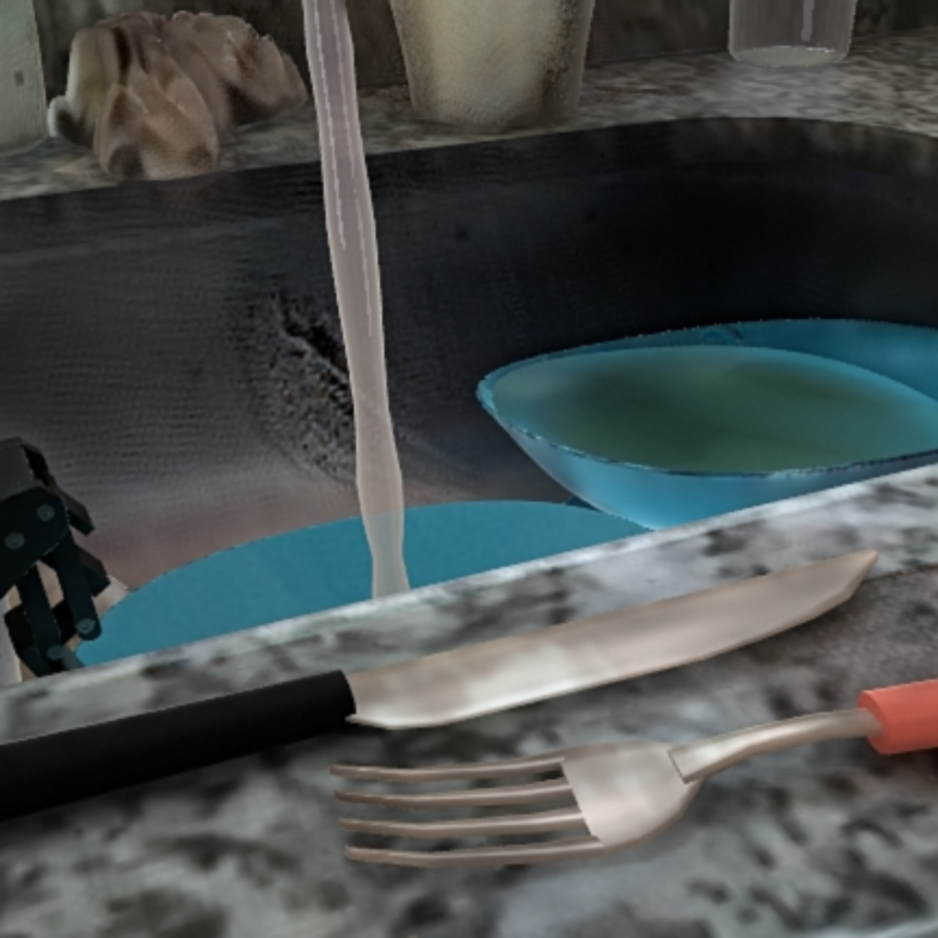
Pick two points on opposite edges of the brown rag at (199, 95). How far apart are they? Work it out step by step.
Real size: about 11.0 cm
Edge pixels: (56, 95), (305, 95)
Size in the image = 305 - 56 = 249 px
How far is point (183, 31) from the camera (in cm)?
57.2
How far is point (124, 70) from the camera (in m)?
0.551
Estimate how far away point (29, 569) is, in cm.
33.6
